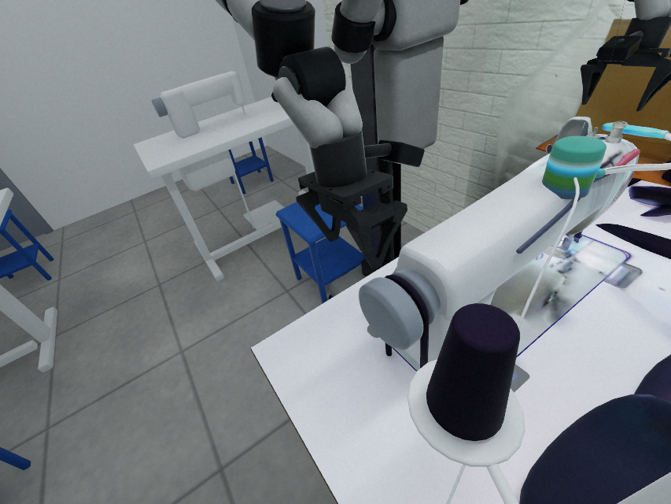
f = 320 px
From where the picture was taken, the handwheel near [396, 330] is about 14.5 in away.
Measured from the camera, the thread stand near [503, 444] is 9.9 in away.
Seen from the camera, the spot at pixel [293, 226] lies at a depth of 54.5 in.
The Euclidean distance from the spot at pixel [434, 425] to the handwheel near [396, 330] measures 4.6 in.
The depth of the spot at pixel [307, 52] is 12.1 in.
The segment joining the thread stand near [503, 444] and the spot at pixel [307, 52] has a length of 14.9 in.
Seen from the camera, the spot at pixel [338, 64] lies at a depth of 12.2 in.
